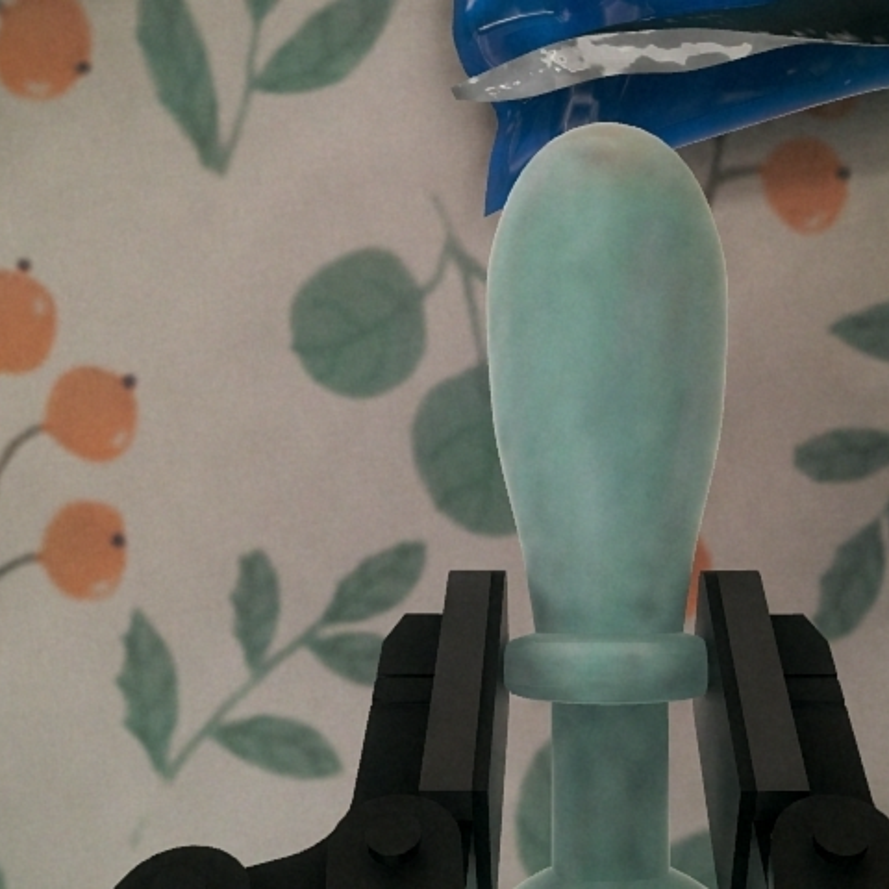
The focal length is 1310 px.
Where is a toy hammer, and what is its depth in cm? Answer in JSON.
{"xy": [604, 223], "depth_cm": 14.8}
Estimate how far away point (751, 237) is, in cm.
27.8
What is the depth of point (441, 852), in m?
0.12
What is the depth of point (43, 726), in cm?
27.8
